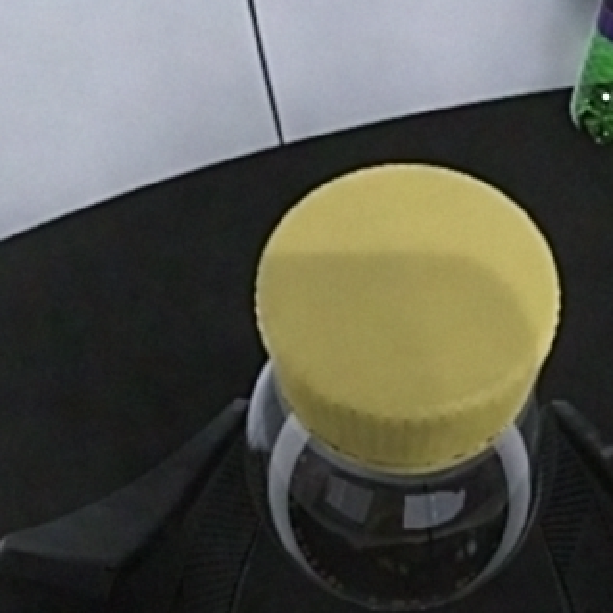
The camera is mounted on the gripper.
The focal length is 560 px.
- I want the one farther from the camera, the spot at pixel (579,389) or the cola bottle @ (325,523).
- the spot at pixel (579,389)
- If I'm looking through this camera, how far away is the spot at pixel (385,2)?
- approx. 33.2 centimeters
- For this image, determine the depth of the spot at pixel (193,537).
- approx. 8.0 centimeters
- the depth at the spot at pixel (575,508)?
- approx. 8.9 centimeters
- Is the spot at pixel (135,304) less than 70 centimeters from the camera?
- yes
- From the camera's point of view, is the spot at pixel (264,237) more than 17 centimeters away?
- yes
